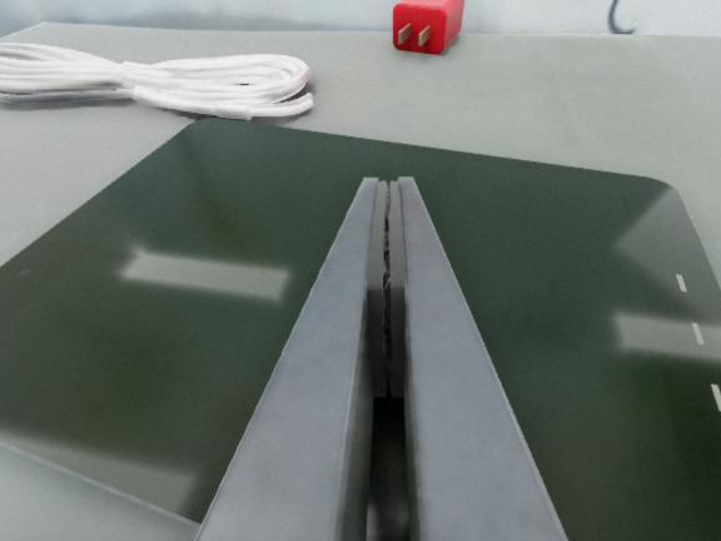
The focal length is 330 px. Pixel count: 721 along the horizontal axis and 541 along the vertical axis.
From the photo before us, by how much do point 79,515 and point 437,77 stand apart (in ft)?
0.75

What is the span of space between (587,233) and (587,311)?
30 mm

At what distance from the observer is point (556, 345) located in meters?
0.07

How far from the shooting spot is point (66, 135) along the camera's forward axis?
0.17 metres

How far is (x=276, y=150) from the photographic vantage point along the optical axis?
14.0 cm

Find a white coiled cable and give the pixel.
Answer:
(68, 65)

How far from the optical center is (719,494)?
5.4 cm

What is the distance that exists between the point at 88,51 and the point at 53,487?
299mm

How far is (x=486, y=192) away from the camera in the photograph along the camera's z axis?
0.11 m

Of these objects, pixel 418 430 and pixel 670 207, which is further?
pixel 670 207

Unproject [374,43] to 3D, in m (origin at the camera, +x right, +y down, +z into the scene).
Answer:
(0.012, -0.162, 0.235)

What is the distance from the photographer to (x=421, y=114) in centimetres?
16.5

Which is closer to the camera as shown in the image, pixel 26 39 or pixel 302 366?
pixel 302 366

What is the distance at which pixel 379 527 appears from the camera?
58 mm

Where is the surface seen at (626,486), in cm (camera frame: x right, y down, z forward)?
(5.0, 4.0, 5.7)

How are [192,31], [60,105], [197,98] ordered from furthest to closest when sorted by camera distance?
[192,31], [60,105], [197,98]

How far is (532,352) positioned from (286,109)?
15.4cm

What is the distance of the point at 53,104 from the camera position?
0.654ft
